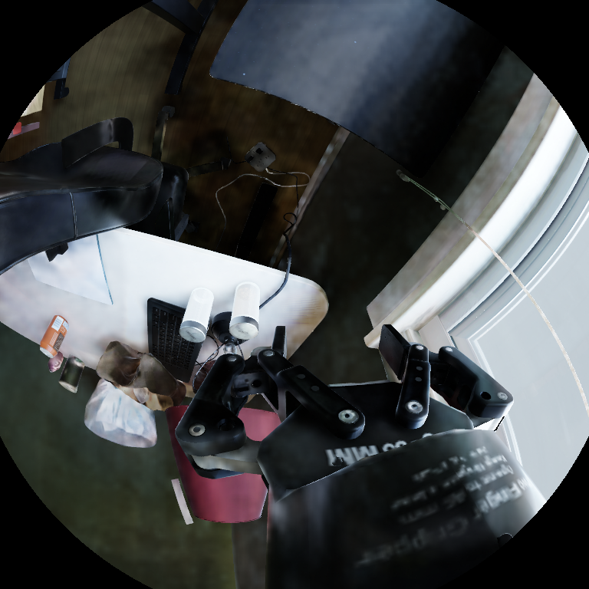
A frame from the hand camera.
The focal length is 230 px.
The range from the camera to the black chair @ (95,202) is 0.161 m.
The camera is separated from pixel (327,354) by 0.502 m.
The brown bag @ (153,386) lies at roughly 0.426 m from the camera.
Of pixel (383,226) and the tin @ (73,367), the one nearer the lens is pixel (383,226).
